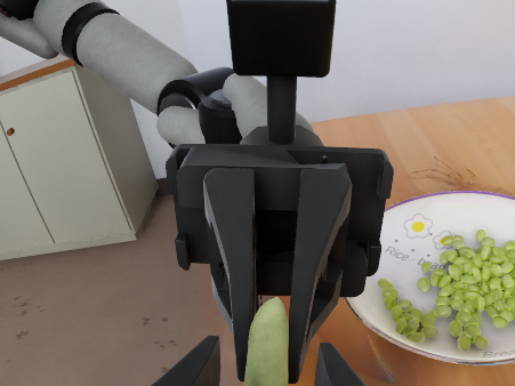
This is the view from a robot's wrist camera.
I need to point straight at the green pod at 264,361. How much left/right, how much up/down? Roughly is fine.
left: 0 cm and down: 1 cm
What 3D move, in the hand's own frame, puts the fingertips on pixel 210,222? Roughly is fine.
left: 3 cm, up: 1 cm and forward: 7 cm
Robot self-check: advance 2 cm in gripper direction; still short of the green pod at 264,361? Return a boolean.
false
